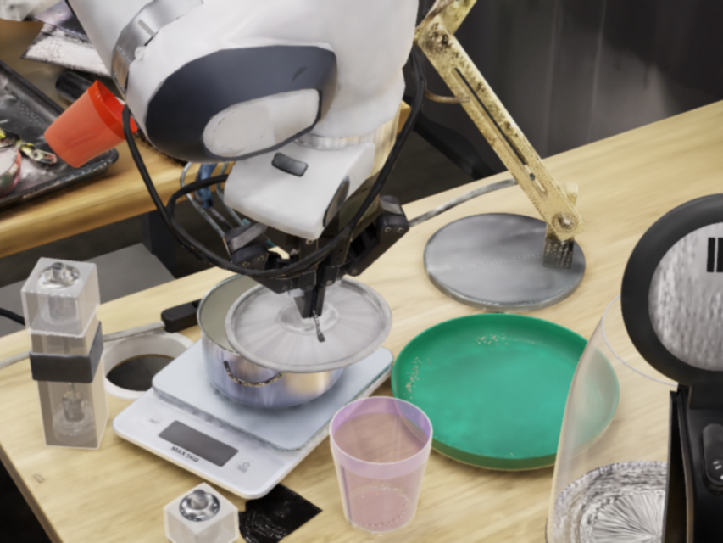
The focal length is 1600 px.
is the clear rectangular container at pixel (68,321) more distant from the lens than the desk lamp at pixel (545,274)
No

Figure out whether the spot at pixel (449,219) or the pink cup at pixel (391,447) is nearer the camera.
pink cup at pixel (391,447)

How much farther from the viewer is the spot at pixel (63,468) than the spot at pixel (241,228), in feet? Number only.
0.6

